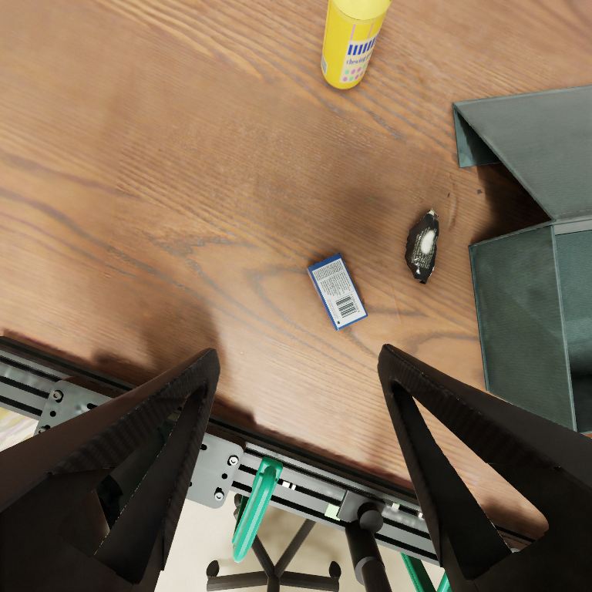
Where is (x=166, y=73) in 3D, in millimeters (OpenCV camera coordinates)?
(-147, -253, 230)

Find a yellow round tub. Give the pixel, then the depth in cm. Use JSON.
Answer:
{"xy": [337, 67], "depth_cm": 21.3}

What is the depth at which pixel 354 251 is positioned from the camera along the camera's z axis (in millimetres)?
241

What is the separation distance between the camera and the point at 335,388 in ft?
0.800

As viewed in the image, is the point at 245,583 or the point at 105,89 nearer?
the point at 105,89

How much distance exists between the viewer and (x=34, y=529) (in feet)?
0.101

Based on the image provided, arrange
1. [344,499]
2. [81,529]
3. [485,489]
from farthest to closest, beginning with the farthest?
[485,489]
[344,499]
[81,529]

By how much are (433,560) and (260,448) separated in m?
0.239

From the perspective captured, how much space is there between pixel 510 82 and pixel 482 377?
357 millimetres

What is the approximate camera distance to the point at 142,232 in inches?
9.18

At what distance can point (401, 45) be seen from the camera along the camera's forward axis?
237 millimetres

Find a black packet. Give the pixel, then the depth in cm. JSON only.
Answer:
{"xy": [418, 253], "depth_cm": 22.8}

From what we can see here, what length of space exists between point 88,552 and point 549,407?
0.354 m

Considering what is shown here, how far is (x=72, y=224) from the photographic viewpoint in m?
0.231

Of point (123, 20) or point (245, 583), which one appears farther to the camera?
point (245, 583)

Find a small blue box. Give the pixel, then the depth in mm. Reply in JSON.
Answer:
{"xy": [338, 287], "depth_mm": 218}

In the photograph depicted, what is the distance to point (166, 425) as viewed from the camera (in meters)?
0.200

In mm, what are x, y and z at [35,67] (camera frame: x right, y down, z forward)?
(-290, -255, 226)

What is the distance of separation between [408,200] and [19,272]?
45.6cm

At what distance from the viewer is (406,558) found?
268 millimetres
